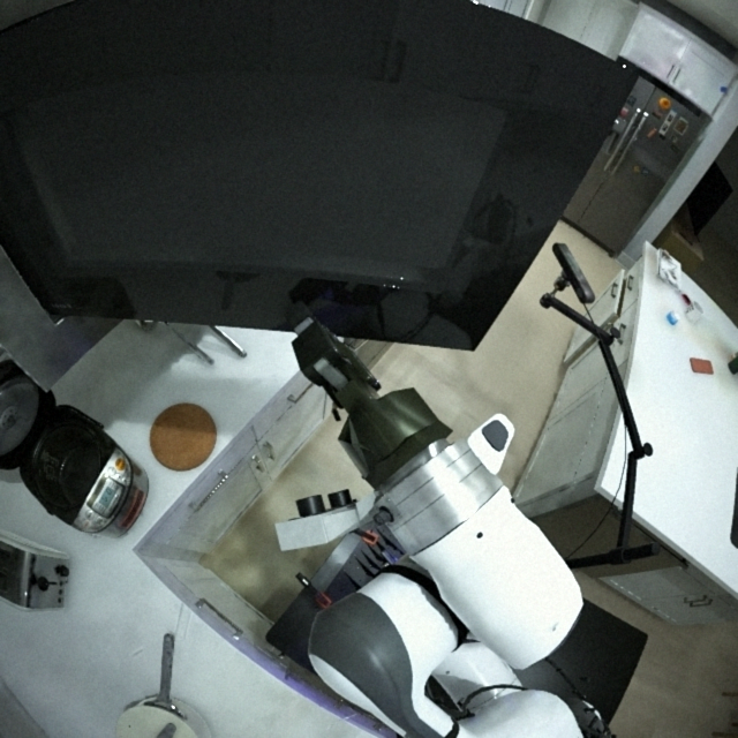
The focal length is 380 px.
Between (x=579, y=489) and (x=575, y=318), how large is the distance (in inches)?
29.58

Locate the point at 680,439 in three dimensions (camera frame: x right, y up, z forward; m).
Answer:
(1.239, -0.282, 1.137)

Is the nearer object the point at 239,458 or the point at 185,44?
the point at 185,44

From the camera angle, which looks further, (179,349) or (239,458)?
(239,458)

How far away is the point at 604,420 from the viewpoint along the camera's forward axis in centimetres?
130.2

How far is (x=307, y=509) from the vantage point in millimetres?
254

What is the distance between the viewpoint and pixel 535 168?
21.7cm

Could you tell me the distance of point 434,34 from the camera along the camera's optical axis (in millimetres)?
146

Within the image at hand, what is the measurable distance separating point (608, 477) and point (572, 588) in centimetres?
103.5

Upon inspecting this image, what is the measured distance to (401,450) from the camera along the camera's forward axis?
0.838ft

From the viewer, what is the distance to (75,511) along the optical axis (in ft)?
1.98

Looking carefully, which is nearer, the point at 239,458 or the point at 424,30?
the point at 424,30

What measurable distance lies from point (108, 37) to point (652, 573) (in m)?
2.21

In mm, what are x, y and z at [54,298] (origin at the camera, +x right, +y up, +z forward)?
(-353, 80, 320)

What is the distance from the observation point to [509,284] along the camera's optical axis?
1.039 ft

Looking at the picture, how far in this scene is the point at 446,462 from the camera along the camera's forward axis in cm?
23.9

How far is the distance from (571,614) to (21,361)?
589 millimetres
